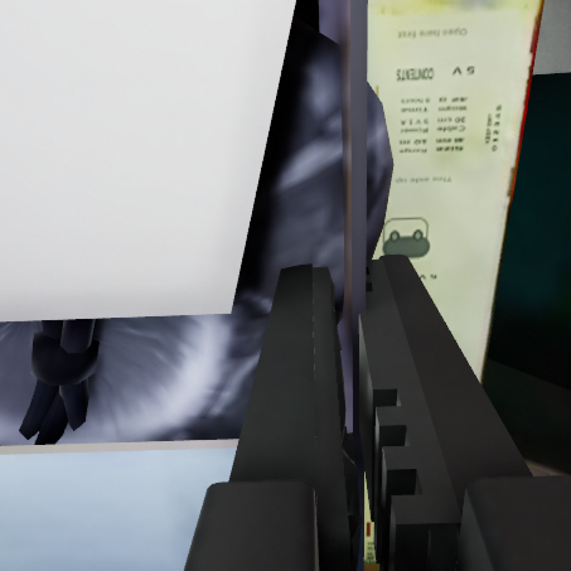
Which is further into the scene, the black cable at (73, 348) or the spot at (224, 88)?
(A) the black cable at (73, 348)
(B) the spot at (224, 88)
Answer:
(A) the black cable at (73, 348)
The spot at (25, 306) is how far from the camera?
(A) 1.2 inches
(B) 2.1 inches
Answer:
(B) 2.1 inches
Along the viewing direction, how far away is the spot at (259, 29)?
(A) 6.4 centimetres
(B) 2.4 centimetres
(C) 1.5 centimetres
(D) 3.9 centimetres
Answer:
(D) 3.9 centimetres
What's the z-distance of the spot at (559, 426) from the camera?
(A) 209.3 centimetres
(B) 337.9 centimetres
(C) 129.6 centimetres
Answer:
(C) 129.6 centimetres
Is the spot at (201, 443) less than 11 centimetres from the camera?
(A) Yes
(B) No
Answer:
(A) Yes
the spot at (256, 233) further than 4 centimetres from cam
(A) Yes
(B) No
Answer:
(A) Yes
